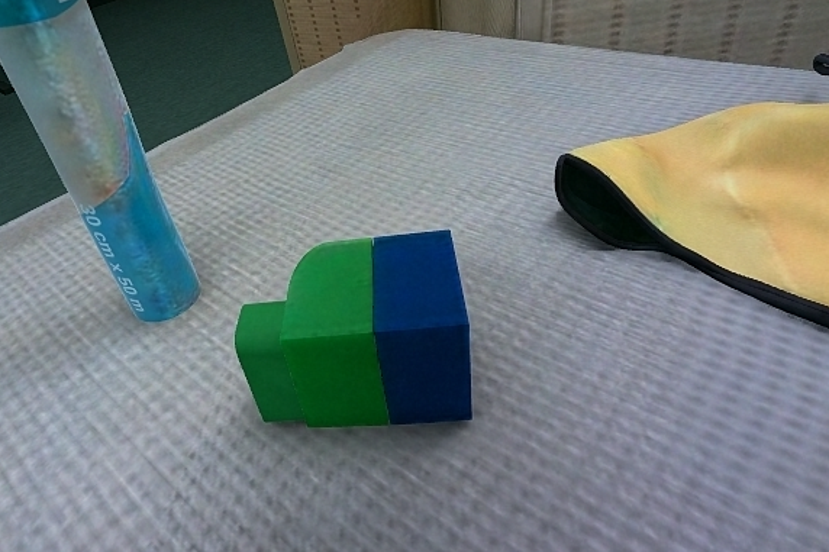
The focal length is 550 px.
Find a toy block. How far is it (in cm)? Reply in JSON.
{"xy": [428, 304], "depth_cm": 22.8}
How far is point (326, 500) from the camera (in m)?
0.231
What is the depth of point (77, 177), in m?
0.278
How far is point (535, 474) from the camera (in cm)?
22.7
